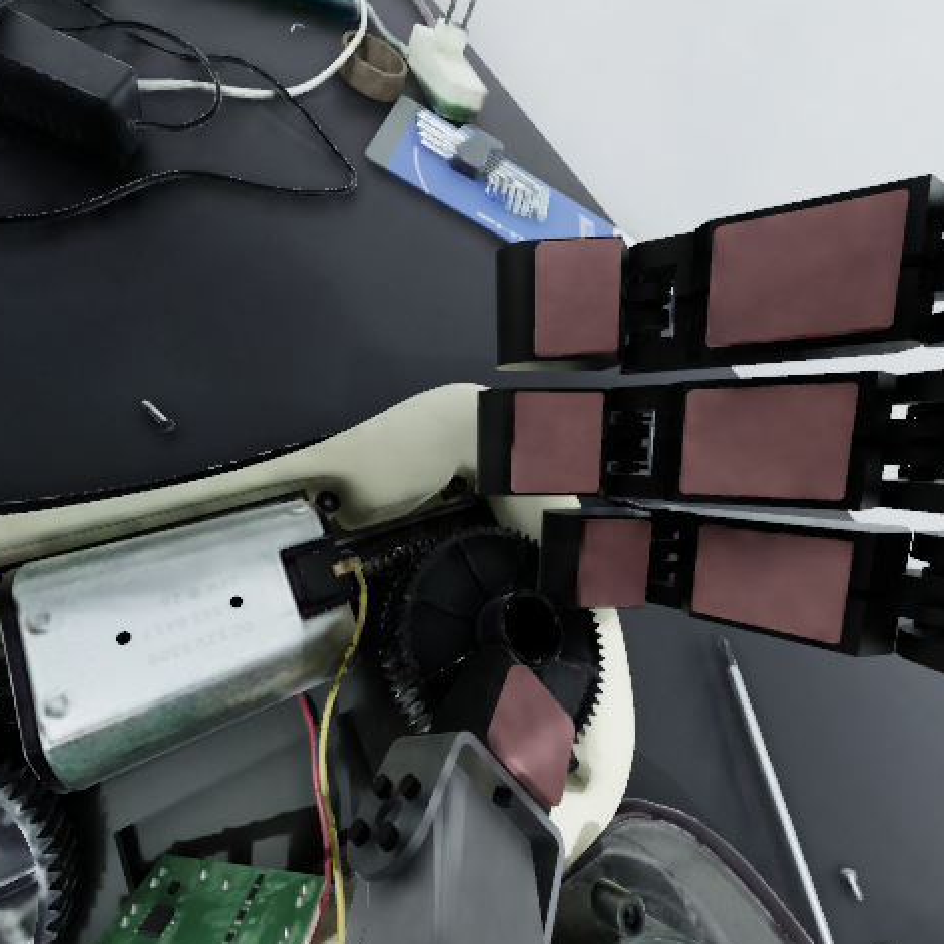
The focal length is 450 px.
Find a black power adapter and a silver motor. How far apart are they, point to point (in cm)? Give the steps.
Black power adapter: at (59, 69), depth: about 19.3 cm
Silver motor: at (79, 638), depth: about 9.1 cm
Offset in the image plane: about 23.0 cm
Depth offset = 19.3 - 9.1 = 10.2 cm
Straight-line distance = sqrt(offset in the image plane^2 + depth offset^2) = sqrt(23.0^2 + 10.2^2) = 25.2 cm
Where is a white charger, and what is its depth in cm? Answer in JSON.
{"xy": [443, 47], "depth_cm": 34.7}
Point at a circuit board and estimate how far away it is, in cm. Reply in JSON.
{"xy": [171, 928], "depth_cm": 9.3}
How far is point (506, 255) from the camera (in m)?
0.102
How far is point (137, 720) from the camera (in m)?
0.091
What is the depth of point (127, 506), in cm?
11.8
